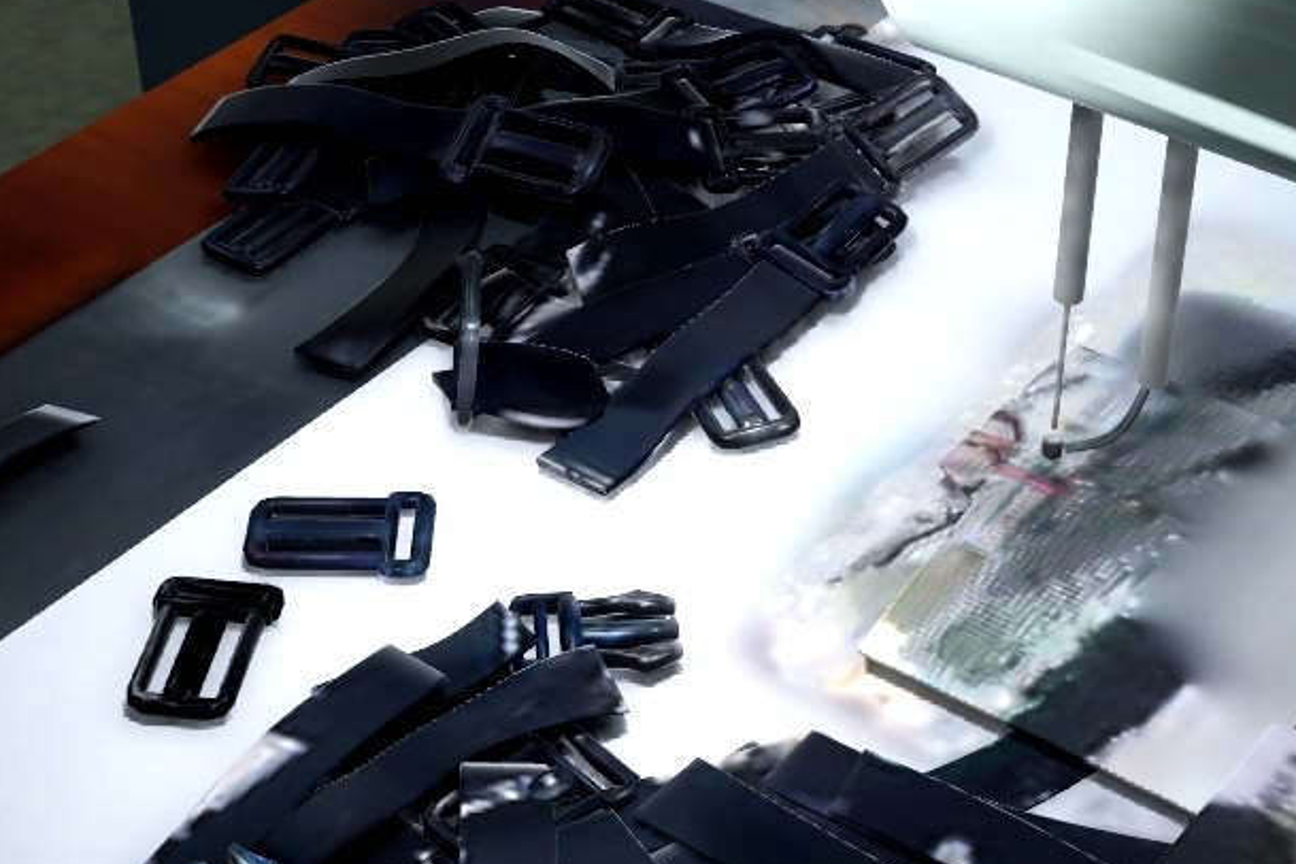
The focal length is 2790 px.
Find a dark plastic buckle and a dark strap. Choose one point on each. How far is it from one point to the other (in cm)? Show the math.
Dark plastic buckle: pixel (360, 530), depth: about 65.3 cm
Dark strap: pixel (577, 690), depth: about 60.4 cm
Gap across the image: about 6.1 cm
Depth gap = 65.3 - 60.4 = 4.9 cm
Total distance = sqrt(gap across the image^2 + depth gap^2) = sqrt(6.1^2 + 4.9^2) = 7.8 cm
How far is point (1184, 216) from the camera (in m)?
0.622
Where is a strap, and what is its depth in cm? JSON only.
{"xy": [679, 32], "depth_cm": 84.4}
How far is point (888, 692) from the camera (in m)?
0.617
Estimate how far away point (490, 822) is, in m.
0.572
